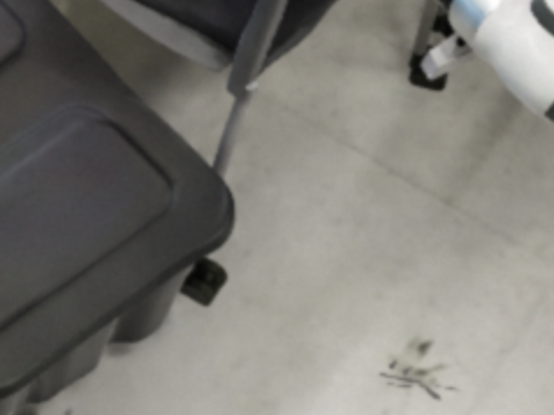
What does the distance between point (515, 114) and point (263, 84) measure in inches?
13.34

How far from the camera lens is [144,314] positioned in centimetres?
525.6

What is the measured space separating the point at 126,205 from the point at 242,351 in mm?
330

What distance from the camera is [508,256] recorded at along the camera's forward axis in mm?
5471

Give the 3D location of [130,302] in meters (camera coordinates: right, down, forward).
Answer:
(-0.176, 0.114, 5.073)

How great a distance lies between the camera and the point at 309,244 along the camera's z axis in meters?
5.448

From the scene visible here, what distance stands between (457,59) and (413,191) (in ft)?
3.616

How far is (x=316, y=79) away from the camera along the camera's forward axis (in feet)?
18.294

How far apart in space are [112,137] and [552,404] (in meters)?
0.679

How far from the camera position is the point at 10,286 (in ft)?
16.595

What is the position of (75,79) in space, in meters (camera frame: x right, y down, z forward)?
(-0.249, -0.157, 5.196)

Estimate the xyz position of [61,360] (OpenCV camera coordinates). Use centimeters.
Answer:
(-26.4, 18.8, 516.9)

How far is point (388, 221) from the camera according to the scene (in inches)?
215.67

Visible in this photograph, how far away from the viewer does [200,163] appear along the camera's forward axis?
5.154 metres

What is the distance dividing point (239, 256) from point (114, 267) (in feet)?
1.249

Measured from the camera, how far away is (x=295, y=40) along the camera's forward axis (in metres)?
5.085

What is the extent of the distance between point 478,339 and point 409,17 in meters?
0.495

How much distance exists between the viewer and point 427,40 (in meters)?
5.522
